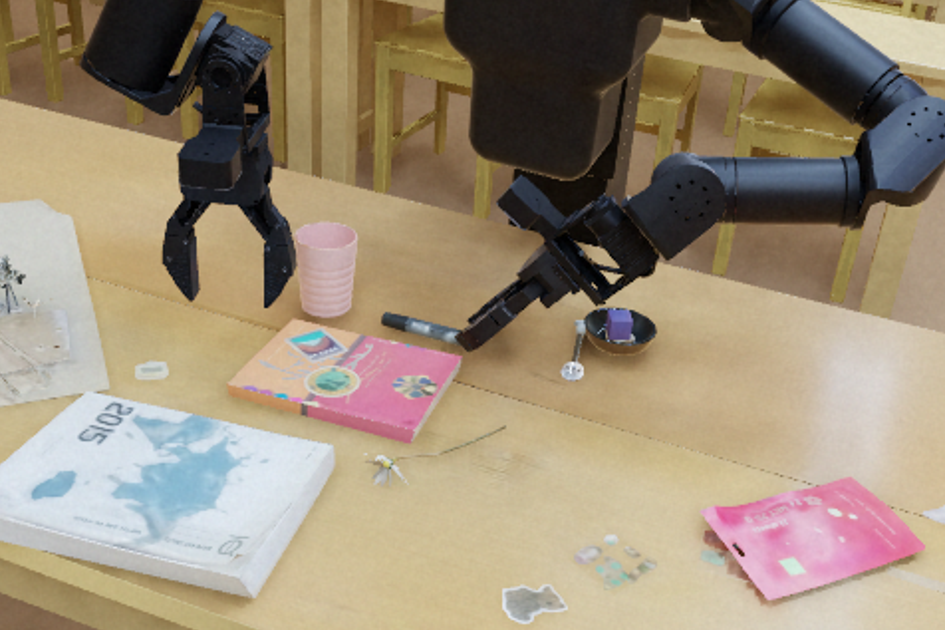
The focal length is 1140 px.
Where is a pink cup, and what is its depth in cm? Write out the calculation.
Pixel: (330, 283)
Opposite edges: (325, 223), (325, 317)
Size in the image = 317 - 223 = 94 px
True size ~ 12.3 cm
Distance from the camera = focal length * true size / size in the image = 1140 * 12.3 / 94 = 149.2 cm
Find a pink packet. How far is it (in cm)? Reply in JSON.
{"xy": [848, 525], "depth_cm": 118.7}
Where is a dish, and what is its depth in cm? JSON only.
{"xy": [594, 320], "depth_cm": 148.9}
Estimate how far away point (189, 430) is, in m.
1.18
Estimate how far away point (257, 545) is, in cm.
104.3
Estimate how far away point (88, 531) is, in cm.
103.9
